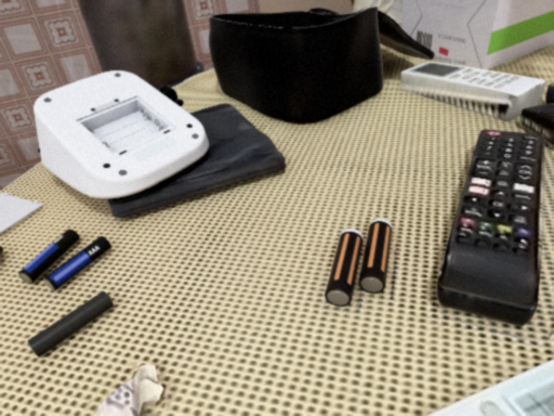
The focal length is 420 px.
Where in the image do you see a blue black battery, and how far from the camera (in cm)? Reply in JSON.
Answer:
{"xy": [43, 260], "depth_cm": 26.7}

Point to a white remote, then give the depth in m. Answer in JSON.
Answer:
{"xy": [496, 86], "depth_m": 0.369}

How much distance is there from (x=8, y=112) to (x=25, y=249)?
1.898 meters

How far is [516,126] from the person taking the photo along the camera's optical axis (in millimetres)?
358

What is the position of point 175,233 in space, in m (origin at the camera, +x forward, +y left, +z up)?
(0.289, 0.069, -0.017)

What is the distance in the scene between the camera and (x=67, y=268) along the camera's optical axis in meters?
0.257

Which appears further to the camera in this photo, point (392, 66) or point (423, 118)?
point (392, 66)

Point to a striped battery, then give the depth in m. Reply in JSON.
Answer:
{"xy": [369, 265], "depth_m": 0.224}

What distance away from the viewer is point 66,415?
189 mm

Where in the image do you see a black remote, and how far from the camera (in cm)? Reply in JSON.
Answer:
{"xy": [512, 221], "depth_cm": 22.1}

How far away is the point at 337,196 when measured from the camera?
0.303m

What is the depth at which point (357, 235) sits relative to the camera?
0.246m

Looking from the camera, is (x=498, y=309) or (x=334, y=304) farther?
(x=334, y=304)

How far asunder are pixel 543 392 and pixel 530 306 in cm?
4.6

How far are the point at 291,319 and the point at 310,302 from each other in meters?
0.014

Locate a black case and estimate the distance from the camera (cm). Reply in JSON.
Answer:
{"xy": [310, 67], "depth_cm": 37.0}

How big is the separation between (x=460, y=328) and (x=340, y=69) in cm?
25.9

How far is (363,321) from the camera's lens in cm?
21.2

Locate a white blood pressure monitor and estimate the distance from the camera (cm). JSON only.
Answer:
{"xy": [121, 137], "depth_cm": 33.4}

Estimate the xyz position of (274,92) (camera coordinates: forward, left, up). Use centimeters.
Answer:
(39.9, 0.3, 10.9)

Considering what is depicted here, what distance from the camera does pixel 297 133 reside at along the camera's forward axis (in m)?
0.393

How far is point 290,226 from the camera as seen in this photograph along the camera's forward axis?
0.281m
